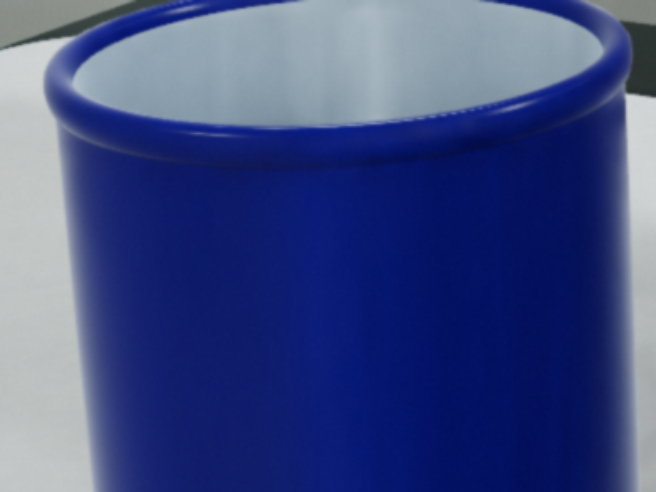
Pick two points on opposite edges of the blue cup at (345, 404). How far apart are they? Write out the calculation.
True size ~ 6.9 cm
Endpoints: (84, 411), (637, 397)
Apparent size = sqrt((637 - 84)**2 + (411 - 397)**2) = 553 px
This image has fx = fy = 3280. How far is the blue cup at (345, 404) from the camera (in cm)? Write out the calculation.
Depth = focal length * true size / apparent size = 3280 * 6.9 / 553 = 40.9 cm
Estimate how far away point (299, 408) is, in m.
0.39
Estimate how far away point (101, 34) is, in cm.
42.0
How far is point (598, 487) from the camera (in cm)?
41.0
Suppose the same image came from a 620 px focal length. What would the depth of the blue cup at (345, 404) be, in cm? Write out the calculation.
Depth = focal length * true size / apparent size = 620 * 6.9 / 553 = 7.7 cm
